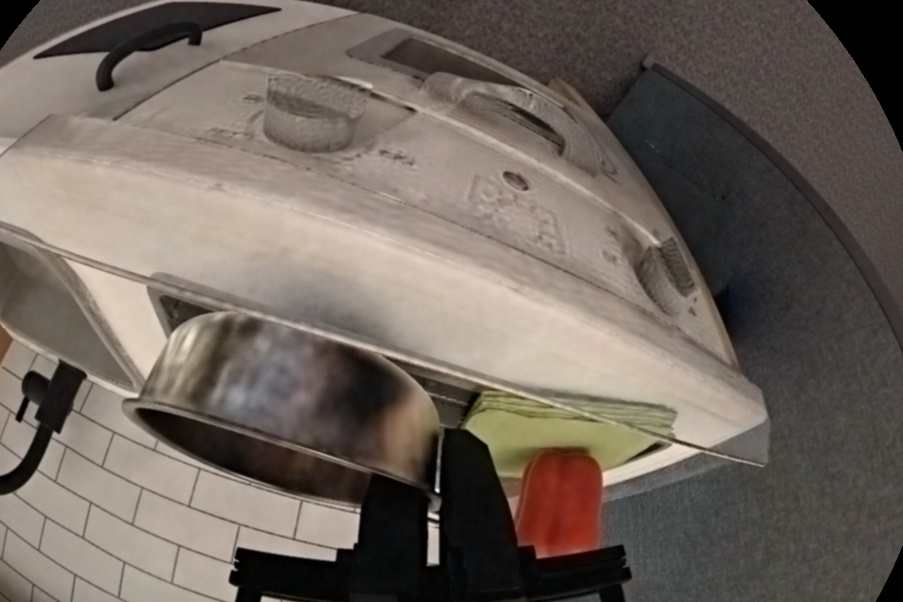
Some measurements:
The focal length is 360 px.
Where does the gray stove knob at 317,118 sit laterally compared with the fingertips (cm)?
3.7 to the left

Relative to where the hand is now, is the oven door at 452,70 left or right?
right

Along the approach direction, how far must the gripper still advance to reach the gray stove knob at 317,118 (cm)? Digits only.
5.8

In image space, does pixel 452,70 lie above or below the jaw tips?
above

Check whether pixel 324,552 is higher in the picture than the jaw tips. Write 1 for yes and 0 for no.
0

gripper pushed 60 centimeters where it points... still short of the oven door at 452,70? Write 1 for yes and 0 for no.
0

